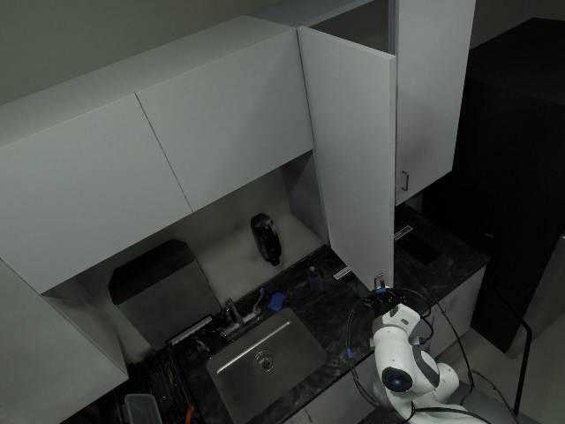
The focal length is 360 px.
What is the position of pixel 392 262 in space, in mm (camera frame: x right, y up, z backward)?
(357, -165, -1183)

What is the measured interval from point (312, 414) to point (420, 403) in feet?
2.319

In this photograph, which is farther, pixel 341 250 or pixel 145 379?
pixel 145 379

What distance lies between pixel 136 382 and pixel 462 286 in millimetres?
1749

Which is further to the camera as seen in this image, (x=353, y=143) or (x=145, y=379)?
(x=145, y=379)

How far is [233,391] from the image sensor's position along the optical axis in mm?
1862

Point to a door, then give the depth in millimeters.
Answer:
(344, 125), 1032 millimeters

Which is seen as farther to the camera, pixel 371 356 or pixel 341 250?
pixel 371 356

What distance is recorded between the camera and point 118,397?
5.489 ft

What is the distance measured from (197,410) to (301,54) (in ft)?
5.041

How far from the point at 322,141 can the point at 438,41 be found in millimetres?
618

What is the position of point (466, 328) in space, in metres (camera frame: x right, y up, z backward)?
(1.238, -0.781, -2.448)

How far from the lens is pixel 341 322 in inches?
73.71

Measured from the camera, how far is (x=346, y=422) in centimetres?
208.8

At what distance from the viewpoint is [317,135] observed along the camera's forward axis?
1.229m

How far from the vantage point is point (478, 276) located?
2066 mm

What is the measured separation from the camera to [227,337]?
1.934 m

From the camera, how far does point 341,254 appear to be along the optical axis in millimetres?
1559
